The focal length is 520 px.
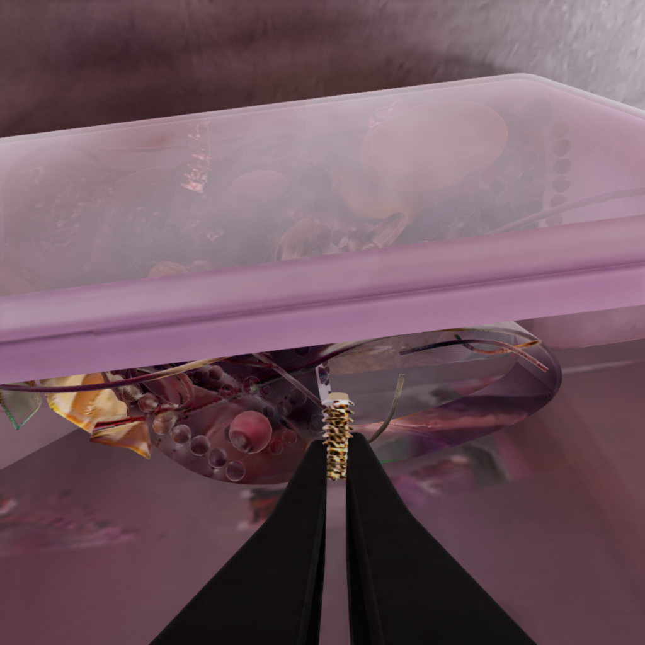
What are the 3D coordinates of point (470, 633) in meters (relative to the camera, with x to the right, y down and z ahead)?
(0.015, 0.032, 0.054)

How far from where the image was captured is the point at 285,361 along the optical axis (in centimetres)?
13.5

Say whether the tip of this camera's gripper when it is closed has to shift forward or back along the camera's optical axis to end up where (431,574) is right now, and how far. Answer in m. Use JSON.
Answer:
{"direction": "back", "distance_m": 0.053}

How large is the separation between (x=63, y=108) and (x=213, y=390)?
80 millimetres

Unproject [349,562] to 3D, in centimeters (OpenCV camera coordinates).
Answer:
(0.5, 4.5, 9.8)

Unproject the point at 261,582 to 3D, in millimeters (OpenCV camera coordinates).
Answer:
(-8, 32, 65)

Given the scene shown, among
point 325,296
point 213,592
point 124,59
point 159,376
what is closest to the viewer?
point 325,296

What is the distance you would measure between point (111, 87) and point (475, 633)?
0.134 meters

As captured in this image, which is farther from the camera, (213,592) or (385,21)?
(385,21)

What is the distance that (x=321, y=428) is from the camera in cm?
13.0

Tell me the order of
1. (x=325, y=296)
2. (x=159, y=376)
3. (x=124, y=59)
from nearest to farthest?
(x=325, y=296), (x=159, y=376), (x=124, y=59)

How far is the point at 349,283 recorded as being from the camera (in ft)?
0.145

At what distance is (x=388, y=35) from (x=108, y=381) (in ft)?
0.351

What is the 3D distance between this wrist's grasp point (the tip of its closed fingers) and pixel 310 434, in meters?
0.017

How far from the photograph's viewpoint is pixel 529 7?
12.4 cm

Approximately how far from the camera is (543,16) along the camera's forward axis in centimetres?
12.5

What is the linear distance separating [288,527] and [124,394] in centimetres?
6.5

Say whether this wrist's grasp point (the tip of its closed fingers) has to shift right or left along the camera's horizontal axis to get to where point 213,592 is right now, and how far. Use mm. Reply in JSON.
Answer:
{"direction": "left", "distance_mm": 16}

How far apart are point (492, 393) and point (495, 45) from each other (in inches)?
4.02

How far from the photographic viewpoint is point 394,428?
0.567 ft

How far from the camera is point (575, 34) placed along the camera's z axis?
0.128 meters

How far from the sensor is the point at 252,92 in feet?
0.433

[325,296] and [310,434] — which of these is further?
[310,434]

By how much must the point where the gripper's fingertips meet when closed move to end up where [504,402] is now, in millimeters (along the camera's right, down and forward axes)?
(55, -5, 52)

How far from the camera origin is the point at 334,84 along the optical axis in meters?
0.132

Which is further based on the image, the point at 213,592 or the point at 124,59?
the point at 124,59

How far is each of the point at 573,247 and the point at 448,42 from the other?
10.3 centimetres
